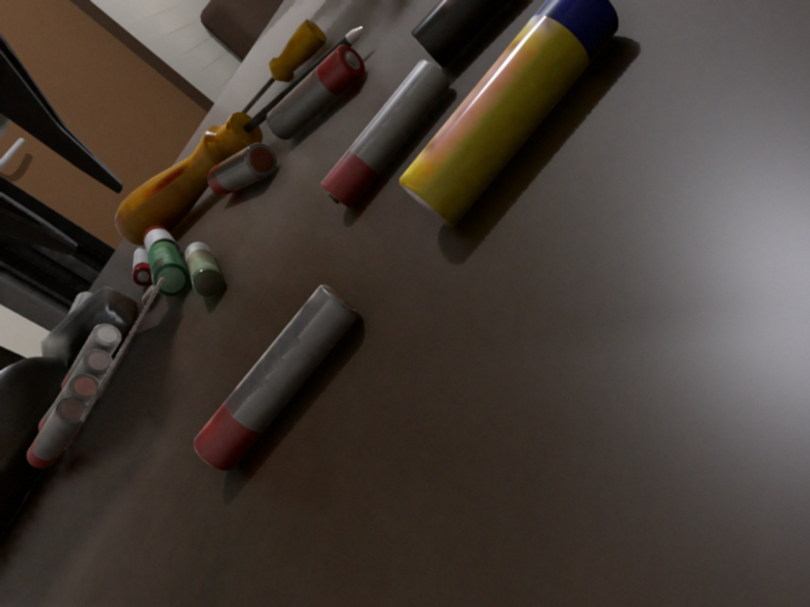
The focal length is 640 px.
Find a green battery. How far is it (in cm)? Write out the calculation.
Pixel: (162, 257)
Endpoints: (151, 274), (184, 263)
Apparent size = sqrt((184 - 151)^2 + (274 - 263)^2) = 35 px
Physical size: about 1.4 cm
Distance = focal length * physical size / apparent size = 640 * 1.4 / 35 = 25.6 cm
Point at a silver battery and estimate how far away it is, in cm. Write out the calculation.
Pixel: (244, 162)
Endpoints: (234, 154), (249, 184)
Apparent size = sqrt((249 - 234)^2 + (184 - 154)^2) = 34 px
Physical size: about 1.4 cm
Distance = focal length * physical size / apparent size = 640 * 1.4 / 34 = 26.4 cm
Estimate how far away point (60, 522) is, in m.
0.209
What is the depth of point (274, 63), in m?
0.359
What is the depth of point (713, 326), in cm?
7.2
